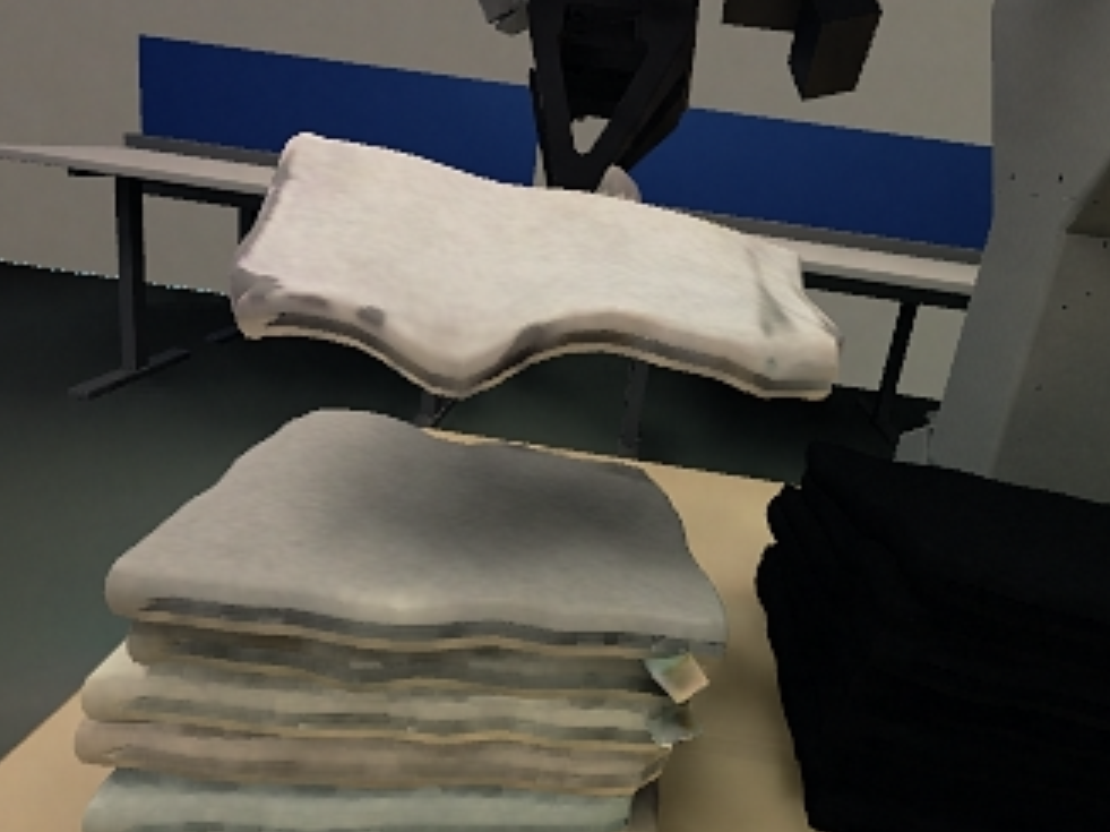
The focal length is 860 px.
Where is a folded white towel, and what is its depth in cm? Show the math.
Position in the image: (694, 286)
Edges: (237, 249), (824, 313)
Apparent size = √((824 − 237)² + (313 − 249)²) = 590 px
Actual size ≈ 15.7 cm
Distance = focal length × actual size / apparent size = 860 × 15.7 / 590 = 22.9 cm
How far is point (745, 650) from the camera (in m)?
0.381
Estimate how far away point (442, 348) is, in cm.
20.3
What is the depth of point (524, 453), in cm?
35.9
